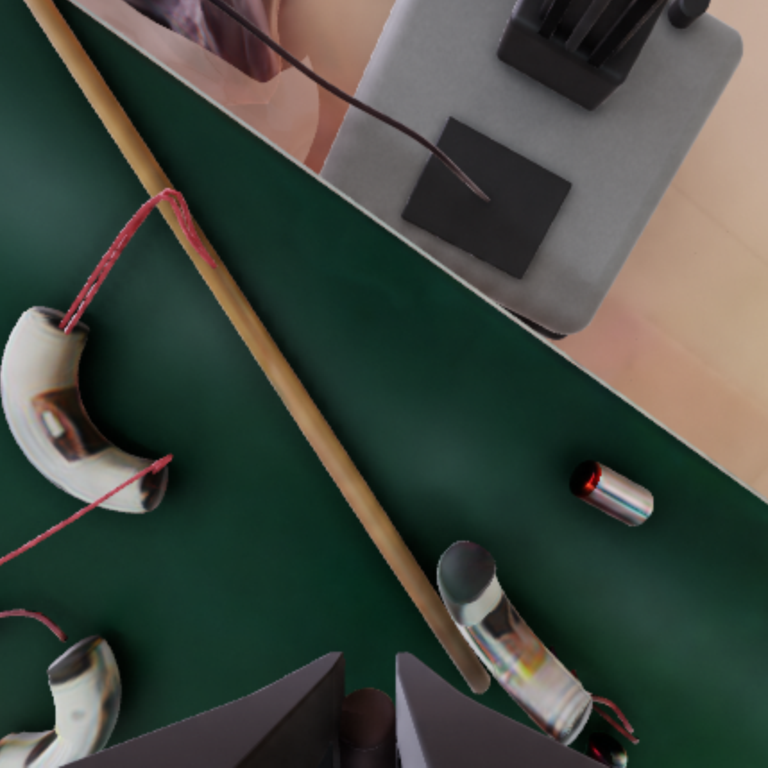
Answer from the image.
**you're the gripper. is the curved tube at 489,634 less than 7 centimetres from your fingertips? Answer yes or no.**
yes

**Is 4.6 centimetres more than the distance from the fingertips to the white curved tube at 47,441? Answer yes or no.**
no

**Tell me how far the end effector's fingertips are from the long wooden stick at 335,457. Use cm. Tell me briefly.**
5.2 centimetres in a straight line.

